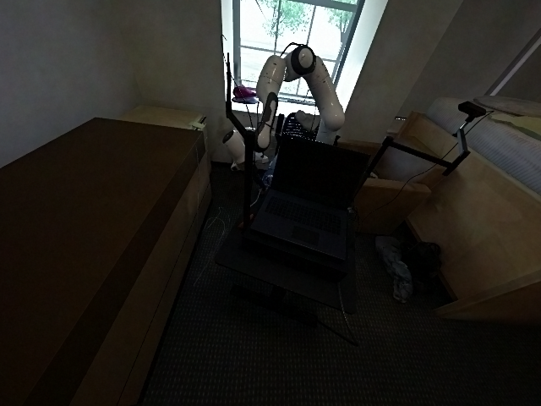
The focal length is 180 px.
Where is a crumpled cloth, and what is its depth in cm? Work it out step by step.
Position in the image: (403, 282)
Edges: (386, 271), (405, 264)
Apparent size = sqrt((405 - 386)^2 + (271 - 264)^2) = 20 px
True size ≈ 17.3 cm
Depth = focal length * true size / apparent size = 180 * 17.3 / 20 = 155.7 cm
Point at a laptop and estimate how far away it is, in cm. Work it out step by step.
Position in the image: (336, 172)
Edges: (296, 247), (323, 143)
Apparent size = sqrt((323 - 296)^2 + (247 - 143)^2) = 107 px
True size ≈ 46.3 cm
Depth = focal length * true size / apparent size = 180 * 46.3 / 107 = 77.9 cm
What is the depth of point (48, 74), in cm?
103.6
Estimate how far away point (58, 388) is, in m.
0.480
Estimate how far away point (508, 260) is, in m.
1.036
